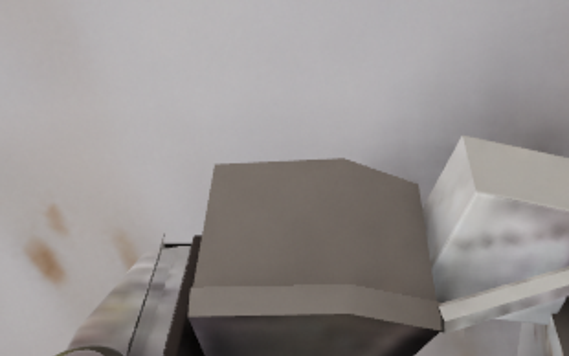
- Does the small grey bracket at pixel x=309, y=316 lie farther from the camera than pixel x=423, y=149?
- Nope.
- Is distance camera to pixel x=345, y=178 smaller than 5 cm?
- Nope.
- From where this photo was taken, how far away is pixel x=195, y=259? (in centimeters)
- Approximately 12.8 cm.
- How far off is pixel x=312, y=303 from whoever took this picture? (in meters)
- Approximately 0.109 m.
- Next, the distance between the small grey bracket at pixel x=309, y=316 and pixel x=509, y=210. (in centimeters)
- Approximately 3.1 cm.
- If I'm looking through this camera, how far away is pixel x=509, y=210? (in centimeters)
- Approximately 12.2 cm.
